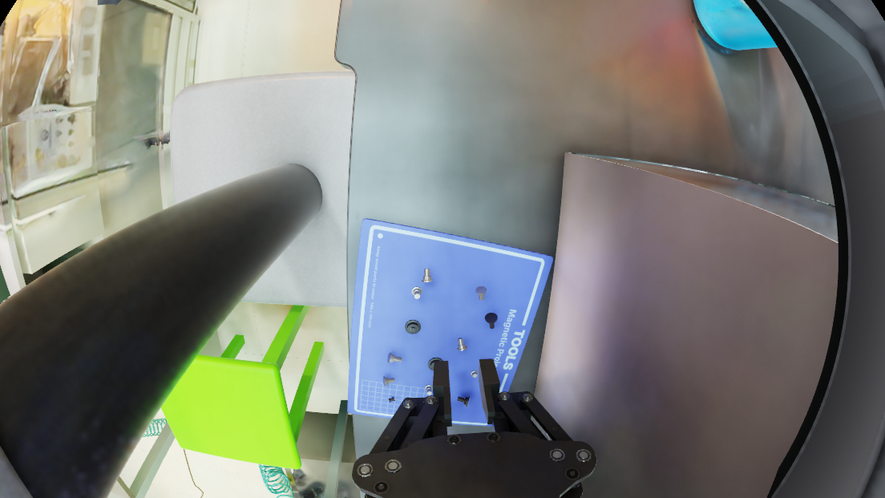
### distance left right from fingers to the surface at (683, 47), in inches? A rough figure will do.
right by 6

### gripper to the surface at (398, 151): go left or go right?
left

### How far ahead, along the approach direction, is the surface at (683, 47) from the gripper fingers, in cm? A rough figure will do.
6

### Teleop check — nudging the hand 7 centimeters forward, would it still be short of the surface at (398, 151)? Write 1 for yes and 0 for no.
0

